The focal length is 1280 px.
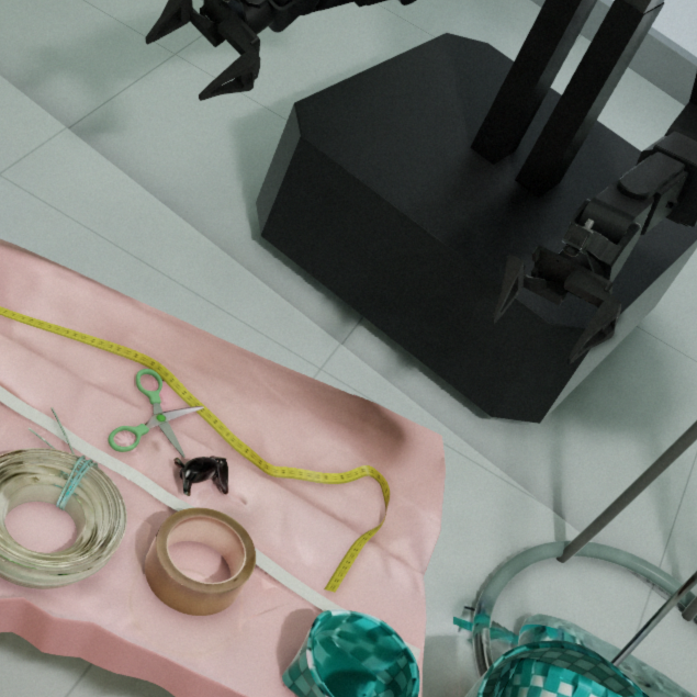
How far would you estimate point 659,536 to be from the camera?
200.2cm

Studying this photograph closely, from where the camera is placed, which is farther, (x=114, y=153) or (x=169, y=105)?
(x=169, y=105)

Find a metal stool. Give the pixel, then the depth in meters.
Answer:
[491, 589], 1.765 meters

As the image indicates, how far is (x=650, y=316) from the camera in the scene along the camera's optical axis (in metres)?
2.423

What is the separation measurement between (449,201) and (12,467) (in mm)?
964

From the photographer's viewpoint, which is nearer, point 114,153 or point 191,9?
point 191,9

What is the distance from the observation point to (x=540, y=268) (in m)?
1.562

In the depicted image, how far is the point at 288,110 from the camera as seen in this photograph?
8.140 ft

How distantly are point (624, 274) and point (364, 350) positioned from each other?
1.404ft

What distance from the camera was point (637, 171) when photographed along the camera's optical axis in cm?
162.0

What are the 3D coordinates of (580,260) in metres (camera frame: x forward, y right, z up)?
(1.501, 0.271, 0.103)

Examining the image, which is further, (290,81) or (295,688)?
(290,81)

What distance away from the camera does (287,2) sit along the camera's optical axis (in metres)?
1.658

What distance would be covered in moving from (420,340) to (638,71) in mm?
1427

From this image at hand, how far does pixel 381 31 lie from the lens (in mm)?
2834

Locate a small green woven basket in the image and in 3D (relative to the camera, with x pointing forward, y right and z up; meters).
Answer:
[363,674], at (1.246, 0.015, -0.318)

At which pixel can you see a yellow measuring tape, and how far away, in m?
(223, 428), 1.409 m

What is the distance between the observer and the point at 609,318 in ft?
4.855

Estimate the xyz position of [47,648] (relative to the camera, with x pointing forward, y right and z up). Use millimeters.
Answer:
(1221, -286, -285)

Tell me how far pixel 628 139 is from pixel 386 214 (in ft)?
3.695
